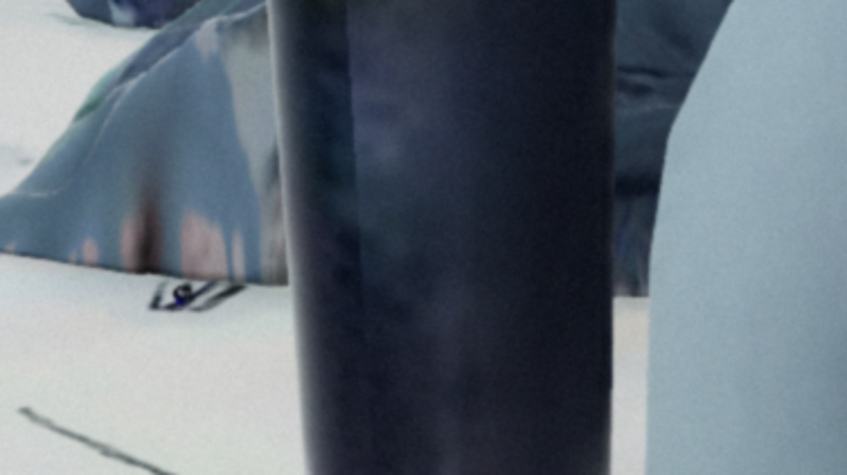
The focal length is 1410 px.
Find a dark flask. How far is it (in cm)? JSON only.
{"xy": [424, 10], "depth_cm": 23.1}
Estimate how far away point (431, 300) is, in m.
0.250
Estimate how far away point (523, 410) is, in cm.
26.1
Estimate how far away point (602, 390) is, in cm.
27.6
